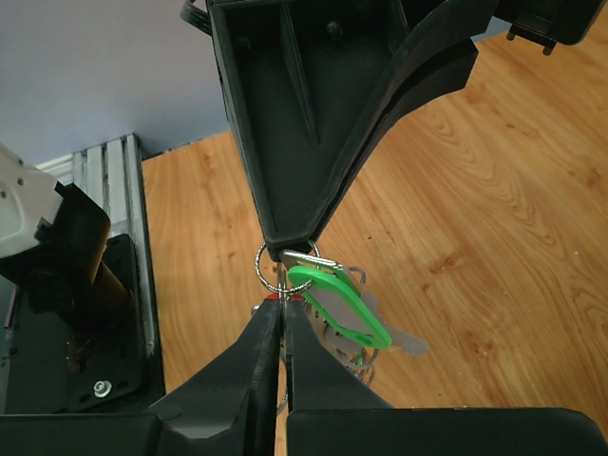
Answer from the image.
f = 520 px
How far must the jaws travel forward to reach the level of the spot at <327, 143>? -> 0.046m.
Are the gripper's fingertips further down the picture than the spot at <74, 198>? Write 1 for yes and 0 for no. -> 1.
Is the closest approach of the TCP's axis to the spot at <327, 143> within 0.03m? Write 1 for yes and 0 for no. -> 1
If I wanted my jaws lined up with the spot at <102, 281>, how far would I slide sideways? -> Left 0.176m.
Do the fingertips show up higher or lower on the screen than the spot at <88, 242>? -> Lower.
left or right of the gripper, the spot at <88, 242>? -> Left.
